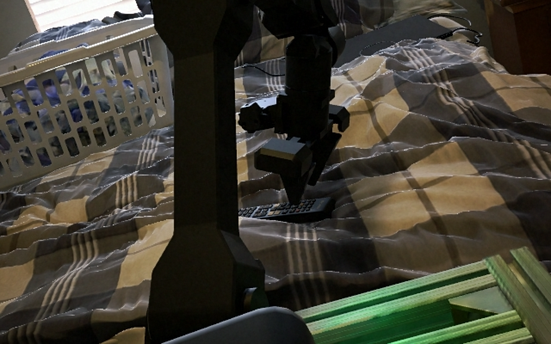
Give me the depth of the white laundry basket at pixel (x=44, y=70). [metres]

~1.39 meters.

Judging from the image, how far is the white laundry basket at pixel (x=44, y=70) from pixel (x=177, y=268)? [metres]

~1.04 meters.

What's farther from the viewpoint: pixel (x=177, y=268) or pixel (x=544, y=1)?

Pixel (x=544, y=1).

Estimate the camera's range to pixel (x=250, y=160). [metres]

~1.11 meters.

Tell me the distance from the camera to pixel (x=63, y=106). [metres]

~1.45 meters.

Measure how far pixel (x=296, y=285) and pixel (x=250, y=160) are from each other. [metres]

~0.45 meters.

closest to cam between pixel (x=296, y=285) and pixel (x=107, y=27)?

Pixel (x=296, y=285).

